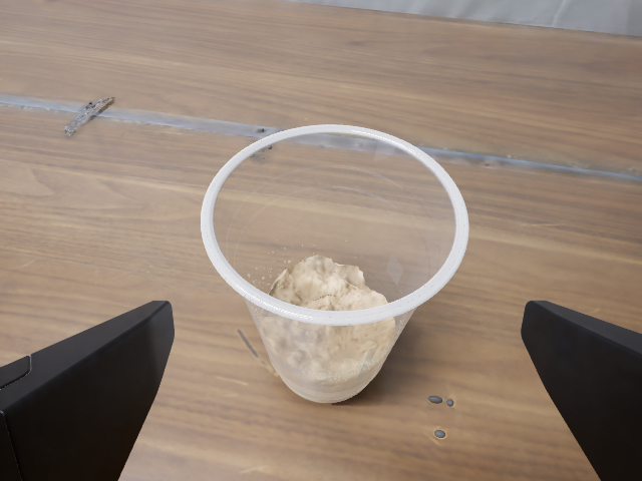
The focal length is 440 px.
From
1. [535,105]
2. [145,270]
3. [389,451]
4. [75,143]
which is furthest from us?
[535,105]

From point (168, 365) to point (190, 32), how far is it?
15.69 inches

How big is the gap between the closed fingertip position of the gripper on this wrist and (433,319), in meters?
0.174

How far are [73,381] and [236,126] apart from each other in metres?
0.343

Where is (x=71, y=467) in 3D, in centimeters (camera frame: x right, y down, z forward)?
(-3.9, 3.6, 6.8)

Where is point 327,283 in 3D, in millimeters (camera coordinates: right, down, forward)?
(3, 22, 229)

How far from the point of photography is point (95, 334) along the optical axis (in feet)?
0.267

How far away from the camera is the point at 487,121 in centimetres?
39.6

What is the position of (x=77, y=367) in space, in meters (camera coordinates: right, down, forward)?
(-0.038, 0.020, 0.069)

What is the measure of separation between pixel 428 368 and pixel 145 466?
0.156 metres

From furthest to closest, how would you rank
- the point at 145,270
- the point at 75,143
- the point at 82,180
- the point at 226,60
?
the point at 226,60
the point at 75,143
the point at 82,180
the point at 145,270

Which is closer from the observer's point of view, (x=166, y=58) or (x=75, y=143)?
(x=75, y=143)

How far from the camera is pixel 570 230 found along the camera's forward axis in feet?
1.033

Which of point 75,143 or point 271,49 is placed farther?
point 271,49

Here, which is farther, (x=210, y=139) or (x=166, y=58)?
(x=166, y=58)

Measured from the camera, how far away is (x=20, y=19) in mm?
507

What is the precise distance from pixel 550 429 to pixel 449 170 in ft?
0.658

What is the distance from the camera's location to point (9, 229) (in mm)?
307

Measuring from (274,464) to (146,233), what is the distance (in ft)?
0.584

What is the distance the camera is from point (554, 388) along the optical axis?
9.5 cm

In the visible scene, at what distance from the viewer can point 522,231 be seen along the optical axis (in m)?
0.314

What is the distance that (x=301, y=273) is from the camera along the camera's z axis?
0.232 m

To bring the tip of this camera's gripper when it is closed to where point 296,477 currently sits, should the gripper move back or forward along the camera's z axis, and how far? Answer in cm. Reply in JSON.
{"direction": "forward", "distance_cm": 10.3}

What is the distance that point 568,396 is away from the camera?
0.091 m

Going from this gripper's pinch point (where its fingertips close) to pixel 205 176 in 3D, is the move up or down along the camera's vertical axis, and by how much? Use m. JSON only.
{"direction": "up", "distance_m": 0.070}

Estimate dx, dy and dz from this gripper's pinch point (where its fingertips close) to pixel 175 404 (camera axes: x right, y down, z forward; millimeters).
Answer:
(-85, 68, 125)

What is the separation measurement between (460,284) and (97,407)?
247mm
